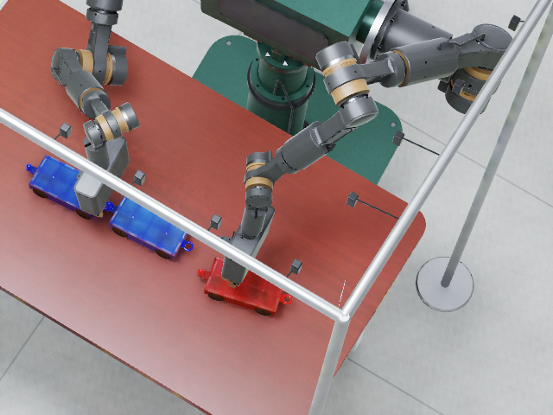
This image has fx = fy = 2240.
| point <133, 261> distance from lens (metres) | 4.51 |
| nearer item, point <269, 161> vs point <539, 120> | point <269, 161> |
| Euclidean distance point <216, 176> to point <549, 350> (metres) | 1.11 |
